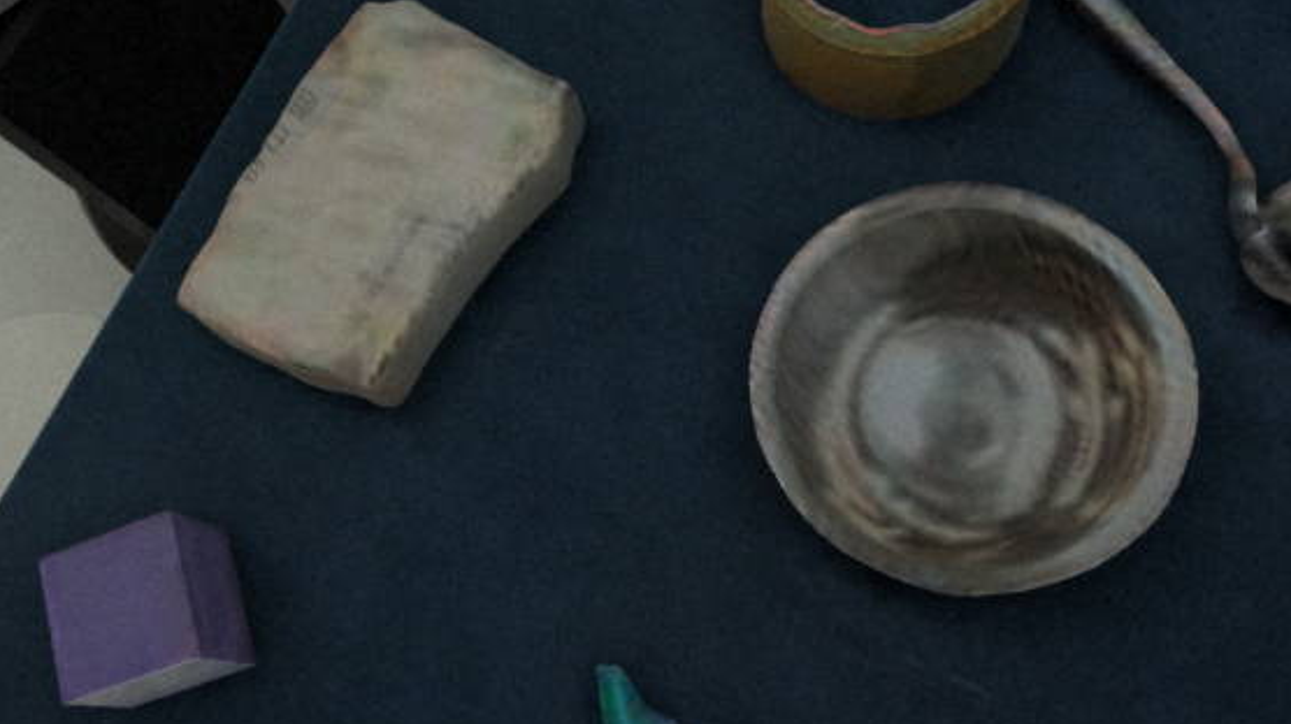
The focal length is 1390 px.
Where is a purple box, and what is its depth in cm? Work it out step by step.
Pixel: (142, 576)
Edges: (51, 631), (238, 588)
Size in the image = √((238 - 51)² + (631 - 588)²) = 192 px
Physical size ≈ 6.7 cm
Depth = focal length · physical size / size in the image = 1390 · 6.7 / 192 = 48.5 cm
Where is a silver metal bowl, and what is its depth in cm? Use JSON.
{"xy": [927, 386], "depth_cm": 48.1}
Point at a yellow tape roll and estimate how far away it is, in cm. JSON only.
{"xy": [960, 52], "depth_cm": 46.9}
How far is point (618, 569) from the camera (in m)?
0.48
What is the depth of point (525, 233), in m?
0.53
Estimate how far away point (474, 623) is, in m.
0.49
